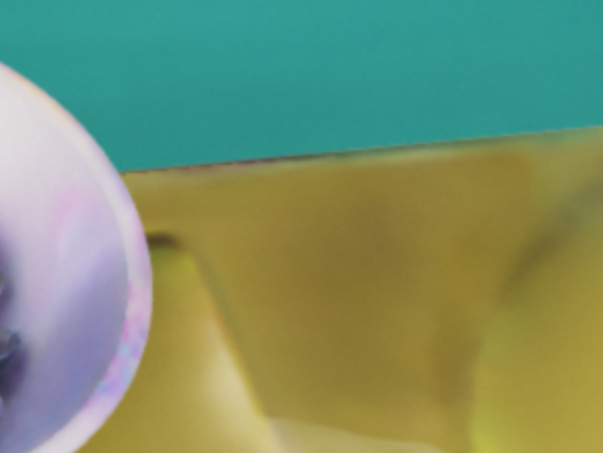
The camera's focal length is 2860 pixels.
the point at column 192, row 31 distance from viewpoint (meters) = 1.8
the point at column 480, row 246 depth from viewpoint (meters) = 0.6
the point at column 95, row 23 or the point at column 237, row 198 nearer camera = point at column 237, row 198
viewer distance to the point at column 60, row 19 (meters) = 1.8
